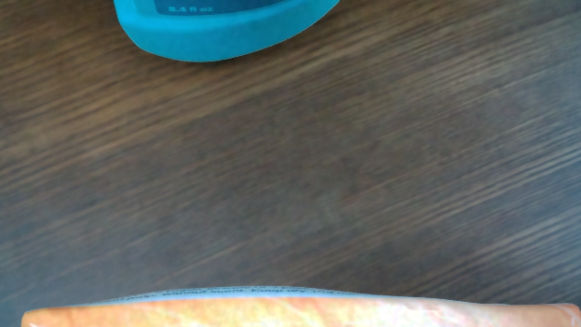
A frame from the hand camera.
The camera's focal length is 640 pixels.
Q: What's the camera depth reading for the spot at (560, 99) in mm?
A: 229
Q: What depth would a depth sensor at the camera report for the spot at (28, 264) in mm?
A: 207
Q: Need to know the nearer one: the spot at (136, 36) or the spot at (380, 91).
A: spot at (136, 36)
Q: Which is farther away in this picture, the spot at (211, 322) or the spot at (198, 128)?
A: spot at (198, 128)
